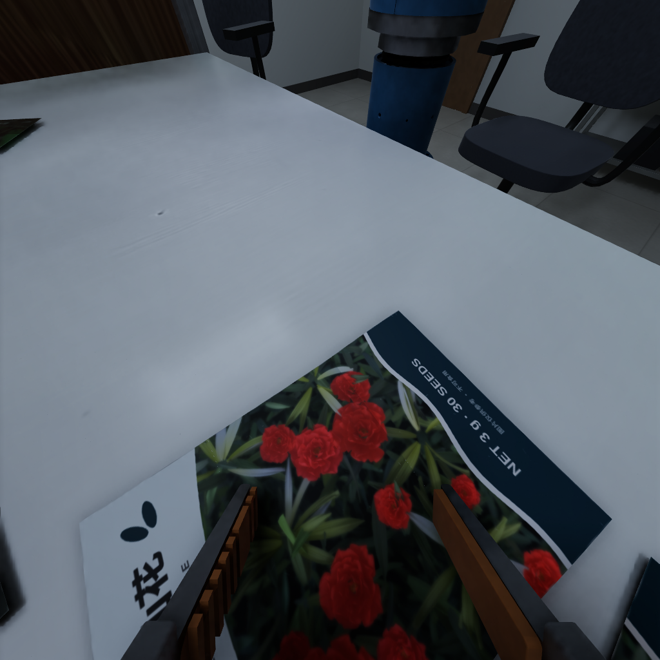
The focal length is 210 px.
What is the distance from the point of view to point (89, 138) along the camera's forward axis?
264 mm

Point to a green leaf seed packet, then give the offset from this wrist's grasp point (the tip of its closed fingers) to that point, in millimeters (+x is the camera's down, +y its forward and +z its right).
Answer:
[12,126], offset (-334, 190, -421)

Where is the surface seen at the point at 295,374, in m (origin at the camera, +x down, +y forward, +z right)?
(0.025, 0.116, -0.019)

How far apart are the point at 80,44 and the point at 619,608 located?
996 mm

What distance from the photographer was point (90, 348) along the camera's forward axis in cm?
12.4

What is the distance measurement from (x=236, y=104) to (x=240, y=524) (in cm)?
49.9

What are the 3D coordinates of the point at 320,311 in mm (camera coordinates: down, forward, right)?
(-12, 136, -6)

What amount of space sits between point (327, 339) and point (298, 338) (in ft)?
0.06

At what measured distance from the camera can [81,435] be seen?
10.2cm

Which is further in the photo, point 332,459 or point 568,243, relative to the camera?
point 568,243

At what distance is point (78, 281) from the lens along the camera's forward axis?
0.15 m

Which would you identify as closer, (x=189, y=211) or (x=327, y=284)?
(x=327, y=284)

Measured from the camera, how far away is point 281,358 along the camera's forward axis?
0.12 meters

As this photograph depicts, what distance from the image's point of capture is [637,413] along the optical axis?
0.11 m

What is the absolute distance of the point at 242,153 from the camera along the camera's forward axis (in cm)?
24.4

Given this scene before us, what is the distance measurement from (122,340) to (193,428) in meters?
0.08

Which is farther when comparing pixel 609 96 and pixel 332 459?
pixel 609 96

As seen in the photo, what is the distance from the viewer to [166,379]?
11.5 cm
